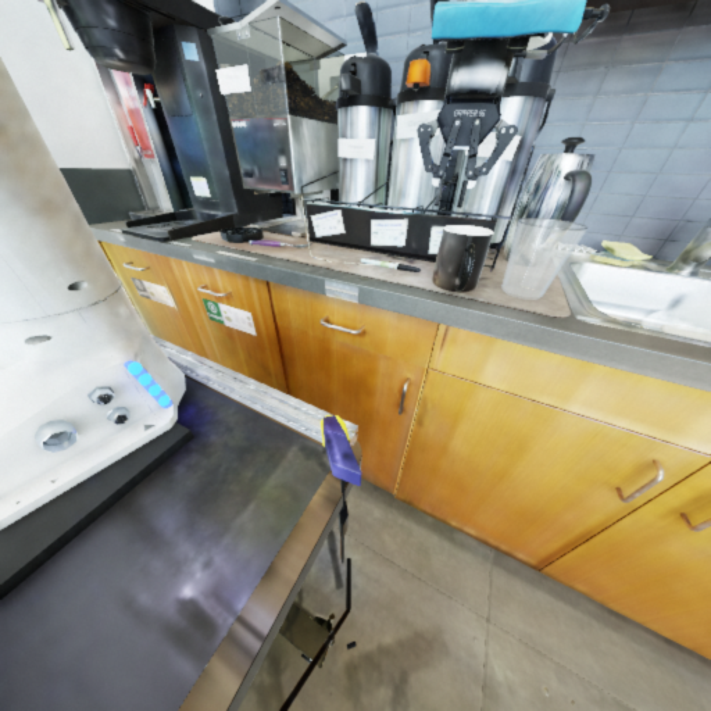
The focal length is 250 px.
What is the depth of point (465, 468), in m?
0.65
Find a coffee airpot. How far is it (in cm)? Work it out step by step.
Pixel: (361, 177)
Endpoints: (336, 102), (392, 102)
Apparent size = 392 - 336 = 56 px
True size ≈ 14.6 cm
Distance from the camera = focal length × true size / apparent size = 250 × 14.6 / 56 = 65.2 cm
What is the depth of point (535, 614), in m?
0.74
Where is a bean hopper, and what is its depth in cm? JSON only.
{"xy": [253, 64], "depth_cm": 57.0}
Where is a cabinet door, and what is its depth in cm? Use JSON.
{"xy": [538, 465], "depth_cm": 53.9}
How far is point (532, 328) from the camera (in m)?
0.39
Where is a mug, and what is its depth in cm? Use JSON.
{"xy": [460, 250], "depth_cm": 41.9}
